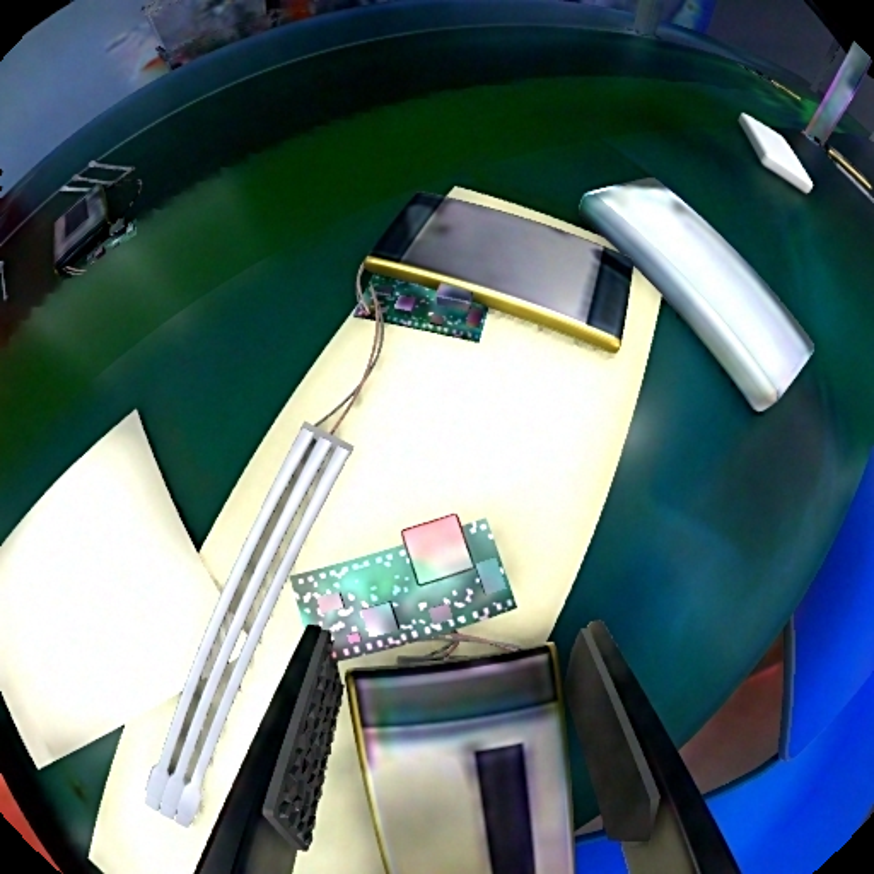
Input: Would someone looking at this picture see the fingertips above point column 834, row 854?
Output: yes
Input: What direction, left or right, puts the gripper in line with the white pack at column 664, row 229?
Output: right
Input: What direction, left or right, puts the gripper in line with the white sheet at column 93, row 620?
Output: left
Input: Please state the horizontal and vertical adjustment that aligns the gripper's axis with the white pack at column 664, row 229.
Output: 0.110 m right; 0.138 m up
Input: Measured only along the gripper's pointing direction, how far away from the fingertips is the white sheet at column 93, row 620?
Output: 0.014 m
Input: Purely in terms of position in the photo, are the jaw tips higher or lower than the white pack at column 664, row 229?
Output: lower
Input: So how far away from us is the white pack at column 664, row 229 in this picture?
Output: 0.159 m
